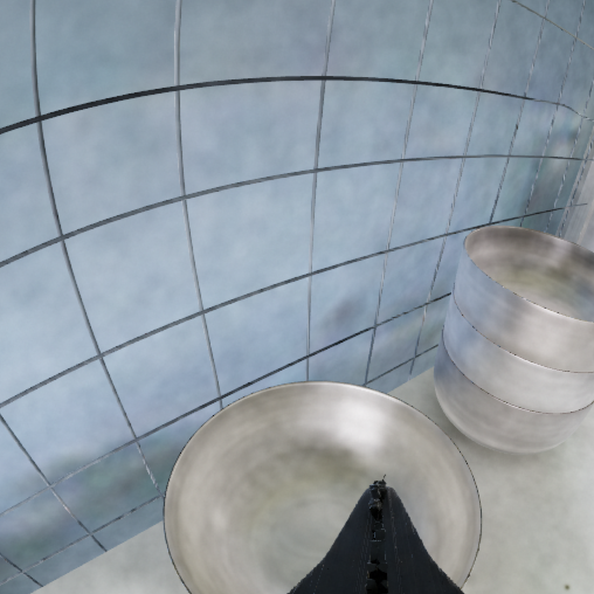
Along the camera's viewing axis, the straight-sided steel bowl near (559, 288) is 11 in out.
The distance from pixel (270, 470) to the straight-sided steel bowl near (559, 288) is 10 in.
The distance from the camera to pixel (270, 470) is 8 in.
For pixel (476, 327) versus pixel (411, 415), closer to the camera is pixel (411, 415).
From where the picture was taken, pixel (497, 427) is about 10 in away.
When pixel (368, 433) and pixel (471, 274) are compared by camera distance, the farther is pixel (471, 274).
